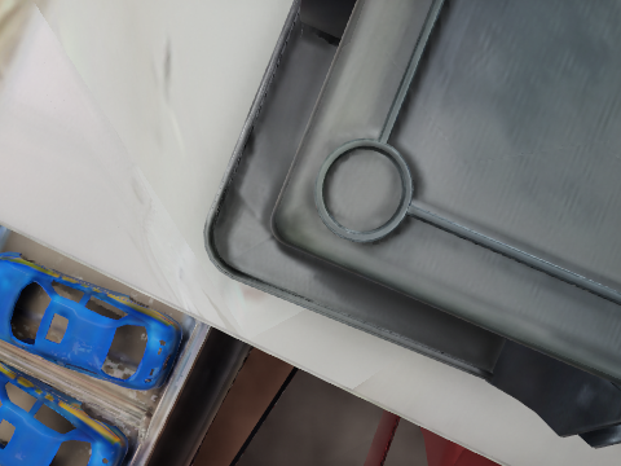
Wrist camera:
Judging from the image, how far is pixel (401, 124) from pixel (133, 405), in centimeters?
38.1 cm
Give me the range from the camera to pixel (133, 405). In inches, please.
18.8 in
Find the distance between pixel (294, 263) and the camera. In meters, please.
0.228 m
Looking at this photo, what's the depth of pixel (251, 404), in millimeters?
664 mm
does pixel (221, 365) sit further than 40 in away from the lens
No
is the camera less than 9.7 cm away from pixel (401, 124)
No
